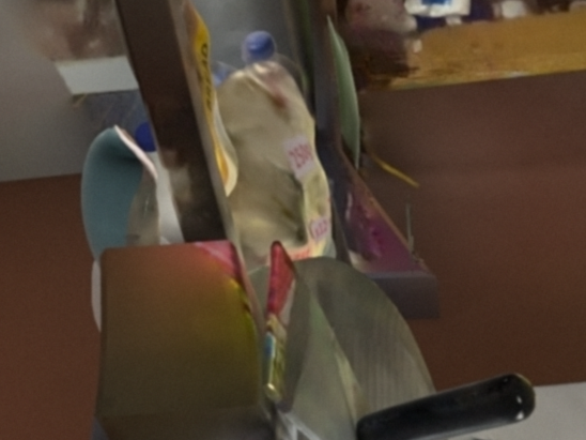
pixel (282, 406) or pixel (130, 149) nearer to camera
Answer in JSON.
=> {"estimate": "pixel (282, 406)"}
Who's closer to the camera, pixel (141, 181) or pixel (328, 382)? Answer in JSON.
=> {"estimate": "pixel (328, 382)"}
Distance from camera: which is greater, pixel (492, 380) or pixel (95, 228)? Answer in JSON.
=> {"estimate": "pixel (95, 228)"}
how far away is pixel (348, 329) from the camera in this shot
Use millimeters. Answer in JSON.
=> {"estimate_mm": 757}
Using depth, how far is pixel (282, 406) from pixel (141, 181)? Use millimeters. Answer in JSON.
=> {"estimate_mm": 222}
